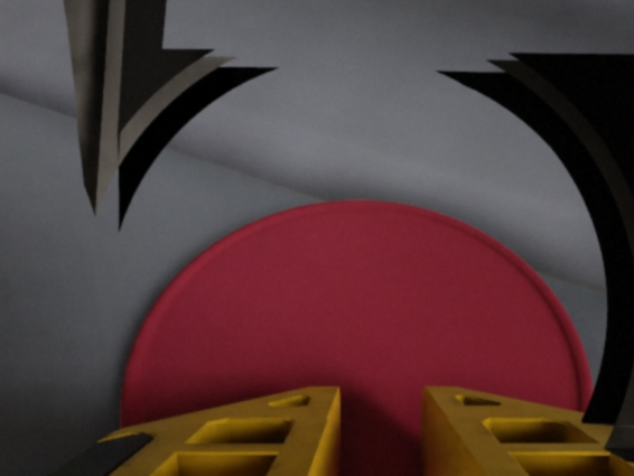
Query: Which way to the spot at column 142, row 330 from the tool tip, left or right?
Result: Left.
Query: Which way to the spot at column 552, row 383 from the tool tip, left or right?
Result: Right.
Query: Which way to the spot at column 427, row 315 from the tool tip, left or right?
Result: Right.
